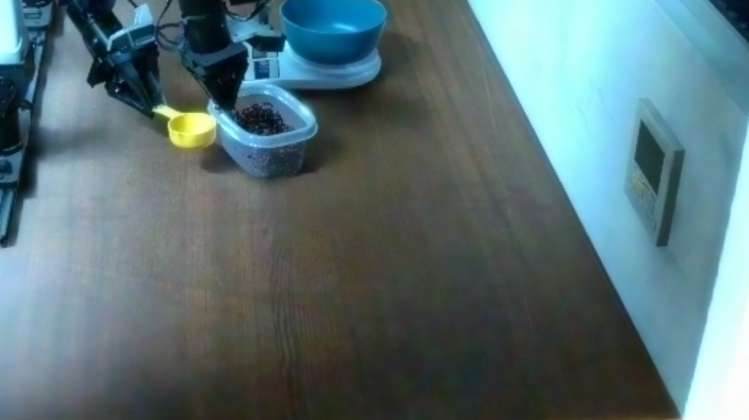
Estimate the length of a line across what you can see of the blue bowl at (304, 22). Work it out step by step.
Physical size ≈ 15.5 cm
Opposite edges: (282, 27), (383, 27)
Size in pixels = 383 − 282 = 101 px
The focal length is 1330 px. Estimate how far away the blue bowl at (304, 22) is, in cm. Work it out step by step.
Depth = focal length × physical size ÷ size in pixels = 1330 × 15.5 ÷ 101 = 204.1 cm
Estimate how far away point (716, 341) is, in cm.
131.1
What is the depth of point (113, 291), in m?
1.571
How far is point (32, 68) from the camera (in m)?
1.770
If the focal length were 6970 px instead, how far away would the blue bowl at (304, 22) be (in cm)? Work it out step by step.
Depth = focal length × physical size ÷ size in pixels = 6970 × 15.5 ÷ 101 = 1069.7 cm
